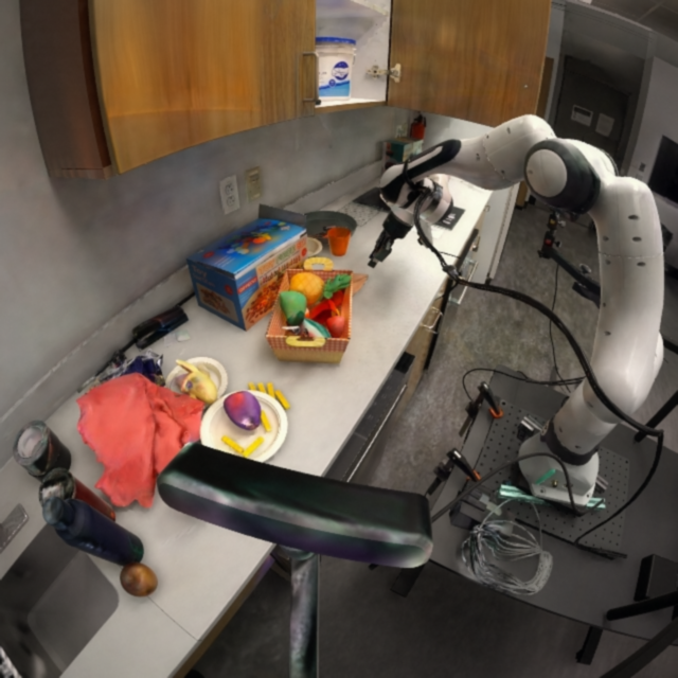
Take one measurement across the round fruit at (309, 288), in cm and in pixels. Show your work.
Physical size ≈ 12.4 cm
Opposite edges: (289, 288), (338, 290)
Size in pixels = √((338 - 289)² + (290 - 288)²) = 49 px
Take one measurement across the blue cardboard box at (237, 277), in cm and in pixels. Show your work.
Physical size ≈ 36.8 cm
Opposite edges: (200, 306), (305, 228)
Size in pixels = √((305 - 200)² + (306 - 228)²) = 131 px
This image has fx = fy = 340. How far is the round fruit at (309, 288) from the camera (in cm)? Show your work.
Depth = focal length × physical size / size in pixels = 340 × 12.4 / 49 = 86.0 cm
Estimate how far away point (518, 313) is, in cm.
234.5
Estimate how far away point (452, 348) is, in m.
2.067
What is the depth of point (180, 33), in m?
0.286
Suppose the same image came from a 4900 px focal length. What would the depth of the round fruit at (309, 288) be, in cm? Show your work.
Depth = focal length × physical size / size in pixels = 4900 × 12.4 / 49 = 1240.0 cm
